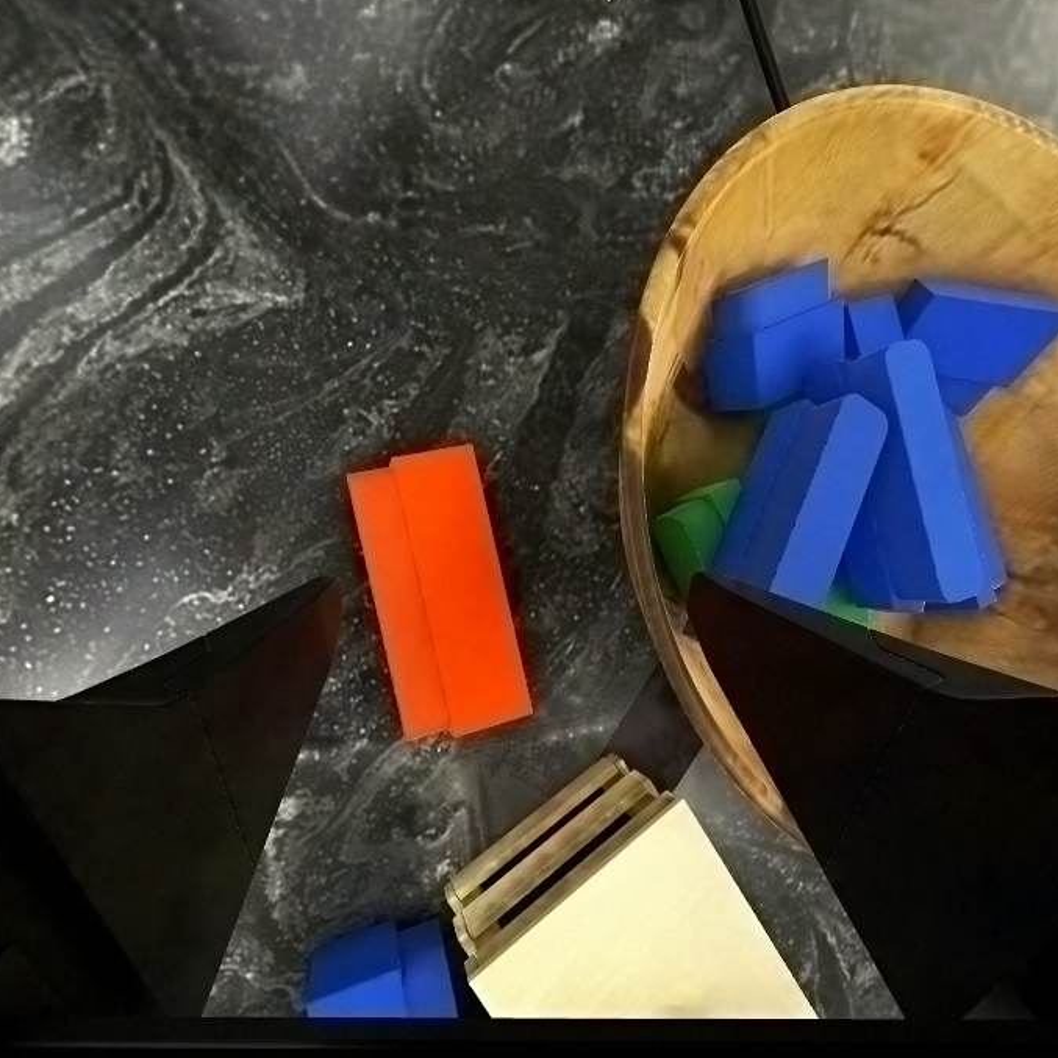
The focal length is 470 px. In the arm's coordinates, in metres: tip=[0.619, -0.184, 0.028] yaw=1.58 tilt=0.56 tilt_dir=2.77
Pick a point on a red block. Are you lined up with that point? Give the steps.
Red block: pixel (452, 585)
Spot straight below the gripper: (442, 591)
Error right in the picture ≈ 0.004 m
Error up in the picture ≈ 0.003 m
Picture right, in the arm's axes = (cos(yaw), sin(yaw)) = (cos(1.58), sin(1.58)) = (-0.009, 1.000)
Picture up, in the arm's axes = (-sin(yaw), cos(yaw)) = (-1.000, -0.009)
Move = error right * picture right + error up * picture up = 0.004 * (-0.009, 1.000) + 0.003 * (-1.000, -0.009) = (-0.003, 0.004) m
New position = tip + move = (0.619, -0.184) + (-0.003, 0.004) = (0.616, -0.180) m
Distance to move = sqrt((-0.003)^2 + 0.004^2) = 0.005 m
Lined up (within 0.02 m)? 0.005 < 0.02, so yes
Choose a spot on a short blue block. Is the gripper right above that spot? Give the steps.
Short blue block: pixel (757, 344)
Spot straight below the gripper: (442, 591)
Error right in the picture ≈ 0.158 m
Error up in the picture ≈ 0.123 m
Picture right, in the arm's axes = (cos(yaw), sin(yaw)) = (cos(1.58), sin(1.58)) = (-0.009, 1.000)
Picture up, in the arm's axes = (-sin(yaw), cos(yaw)) = (-1.000, -0.009)
Move = error right * picture right + error up * picture up = 0.158 * (-0.009, 1.000) + 0.123 * (-1.000, -0.009) = (-0.124, 0.157) m
New position = tip + move = (0.619, -0.184) + (-0.124, 0.157) = (0.495, -0.027) m
Distance to move = sqrt((-0.124)^2 + 0.157^2) = 0.200 m
Lined up (within 0.02 m)? 0.200 >= 0.02, so no
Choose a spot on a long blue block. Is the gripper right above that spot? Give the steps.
Long blue block: pixel (796, 507)
Spot straight below the gripper: (442, 591)
Error right in the picture ≈ 0.147 m
Error up in the picture ≈ 0.036 m
Picture right, in the arm's axes = (cos(yaw), sin(yaw)) = (cos(1.58), sin(1.58)) = (-0.009, 1.000)
Picture up, in the arm's axes = (-sin(yaw), cos(yaw)) = (-1.000, -0.009)
Move = error right * picture right + error up * picture up = 0.147 * (-0.009, 1.000) + 0.036 * (-1.000, -0.009) = (-0.037, 0.147) m
New position = tip + move = (0.619, -0.184) + (-0.037, 0.147) = (0.582, -0.037) m
Distance to move = sqrt((-0.037)^2 + 0.147^2) = 0.152 m
Lined up (within 0.02 m)? 0.152 >= 0.02, so no
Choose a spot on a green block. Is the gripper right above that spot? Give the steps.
Green block: pixel (691, 527)
Spot straight below the gripper: (442, 591)
Error right in the picture ≈ 0.125 m
Error up in the picture ≈ 0.031 m
Picture right, in the arm's axes = (cos(yaw), sin(yaw)) = (cos(1.58), sin(1.58)) = (-0.009, 1.000)
Picture up, in the arm's axes = (-sin(yaw), cos(yaw)) = (-1.000, -0.009)
Move = error right * picture right + error up * picture up = 0.125 * (-0.009, 1.000) + 0.031 * (-1.000, -0.009) = (-0.032, 0.125) m
New position = tip + move = (0.619, -0.184) + (-0.032, 0.125) = (0.587, -0.059) m
Distance to move = sqrt((-0.032)^2 + 0.125^2) = 0.129 m
Lined up (within 0.02 m)? 0.129 >= 0.02, so no
